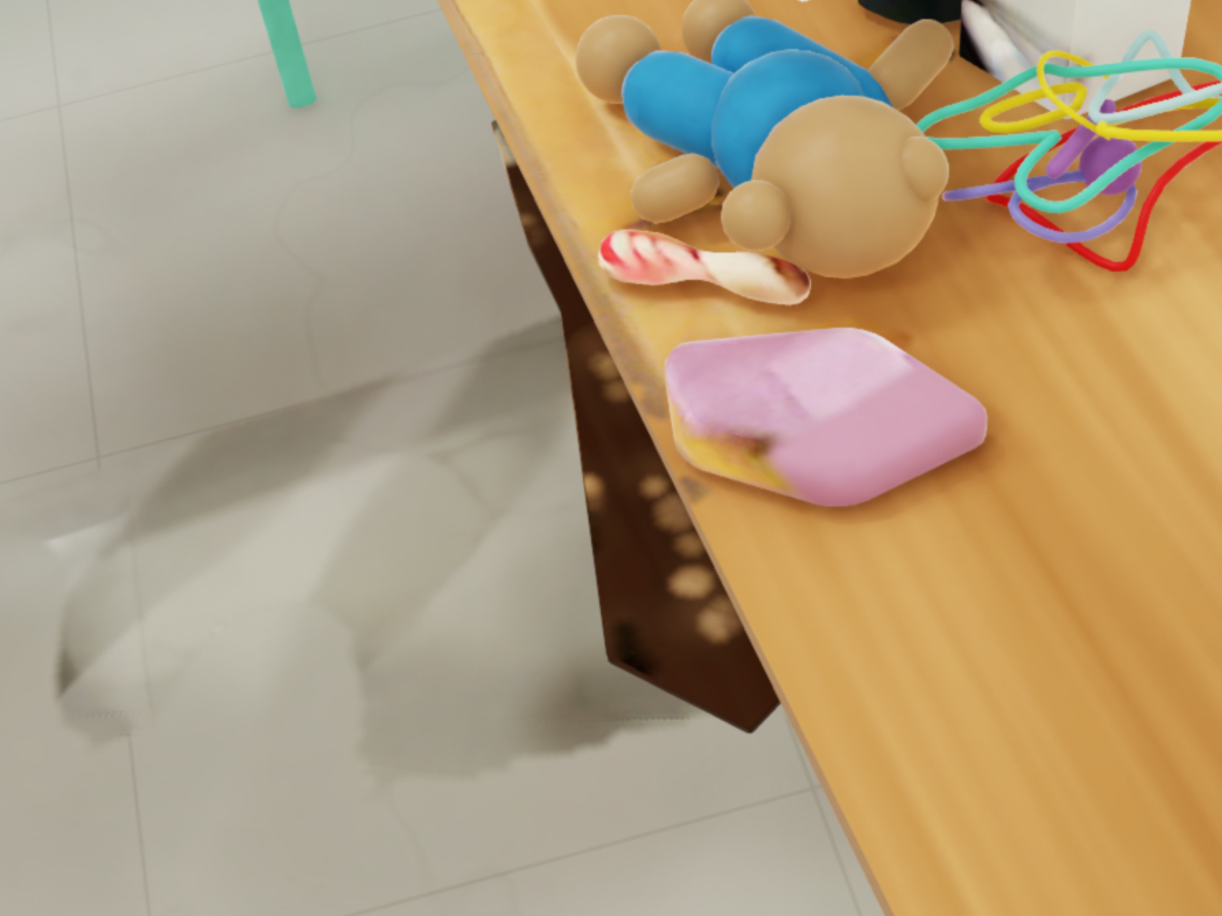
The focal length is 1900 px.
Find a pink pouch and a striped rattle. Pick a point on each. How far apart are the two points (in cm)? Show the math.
Pink pouch: at (826, 387), depth ≈ 98.9 cm
Striped rattle: at (646, 260), depth ≈ 106.9 cm
Difference across the image ≈ 11.6 cm
Depth difference = 106.9 − 98.9 = 8.0 cm
Distance = √(difference across the image² + depth difference²) = √(11.6² + 8.0²) = 14.1 cm
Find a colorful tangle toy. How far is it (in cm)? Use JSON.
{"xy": [1110, 153], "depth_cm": 104.5}
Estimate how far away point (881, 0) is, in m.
1.189
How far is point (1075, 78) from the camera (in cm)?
110.7
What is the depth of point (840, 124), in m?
1.011
